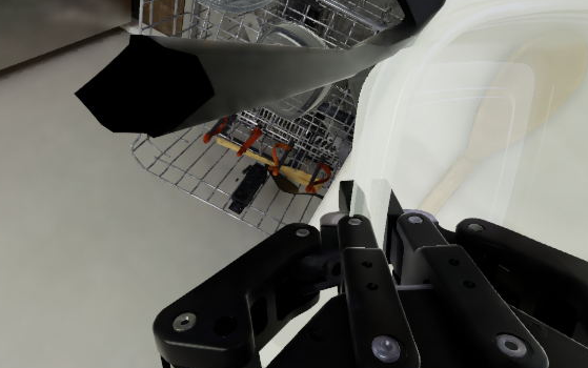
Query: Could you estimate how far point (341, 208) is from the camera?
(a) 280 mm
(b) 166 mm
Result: b
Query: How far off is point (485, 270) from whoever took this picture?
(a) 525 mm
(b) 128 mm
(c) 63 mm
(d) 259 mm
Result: b
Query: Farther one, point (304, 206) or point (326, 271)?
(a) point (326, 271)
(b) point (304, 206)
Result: b
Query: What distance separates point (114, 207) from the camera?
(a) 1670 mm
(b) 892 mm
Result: b
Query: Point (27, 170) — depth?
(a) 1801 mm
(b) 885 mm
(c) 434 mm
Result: b
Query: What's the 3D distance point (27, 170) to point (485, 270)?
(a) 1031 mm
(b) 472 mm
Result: a
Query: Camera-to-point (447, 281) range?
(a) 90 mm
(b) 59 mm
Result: a
